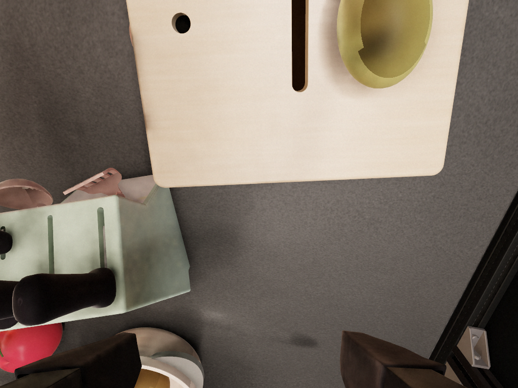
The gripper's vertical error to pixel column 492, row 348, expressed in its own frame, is 0.098 m down.
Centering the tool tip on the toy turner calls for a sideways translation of 0.087 m left.
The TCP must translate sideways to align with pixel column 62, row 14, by 0.133 m left.
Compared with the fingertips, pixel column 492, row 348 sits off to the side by 0.224 m right.
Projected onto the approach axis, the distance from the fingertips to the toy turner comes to 0.105 m.
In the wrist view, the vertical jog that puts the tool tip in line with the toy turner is 0.055 m up.
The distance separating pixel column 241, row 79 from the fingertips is 0.116 m.
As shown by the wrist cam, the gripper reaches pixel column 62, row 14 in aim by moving up.
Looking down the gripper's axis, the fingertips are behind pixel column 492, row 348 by 0.212 m.
